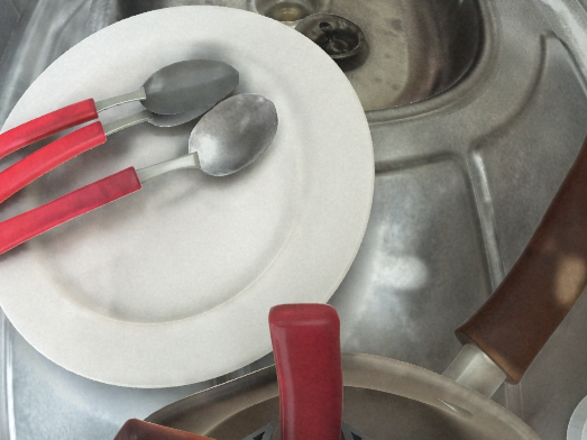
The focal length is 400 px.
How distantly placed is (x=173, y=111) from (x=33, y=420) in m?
0.203

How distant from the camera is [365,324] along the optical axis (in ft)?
0.652

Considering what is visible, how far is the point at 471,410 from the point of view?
120 millimetres

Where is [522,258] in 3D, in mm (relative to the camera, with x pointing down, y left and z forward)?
(16, -84, 131)

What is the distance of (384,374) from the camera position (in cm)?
11.9

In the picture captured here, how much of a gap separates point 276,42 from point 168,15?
0.080 metres

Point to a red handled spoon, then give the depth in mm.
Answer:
(159, 89), 228 mm

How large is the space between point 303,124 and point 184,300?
0.367ft

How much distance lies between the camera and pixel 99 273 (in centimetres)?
20.2

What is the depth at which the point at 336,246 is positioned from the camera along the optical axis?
0.181 m

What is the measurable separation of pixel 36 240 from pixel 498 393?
273 mm

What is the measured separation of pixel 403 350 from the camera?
19.3cm

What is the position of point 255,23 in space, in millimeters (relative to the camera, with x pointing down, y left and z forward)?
(-123, 25, 229)

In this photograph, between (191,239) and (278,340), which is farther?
(191,239)

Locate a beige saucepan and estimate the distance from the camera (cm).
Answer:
(456, 432), 16.9 cm

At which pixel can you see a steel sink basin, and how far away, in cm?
[456, 26], 32.2 cm

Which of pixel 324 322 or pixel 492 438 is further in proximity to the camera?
pixel 492 438

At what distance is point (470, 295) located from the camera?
0.661 ft

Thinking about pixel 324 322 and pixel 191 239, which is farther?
pixel 191 239

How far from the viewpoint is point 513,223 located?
8.43 inches

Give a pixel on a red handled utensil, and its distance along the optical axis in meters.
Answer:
(312,333), 0.087 meters
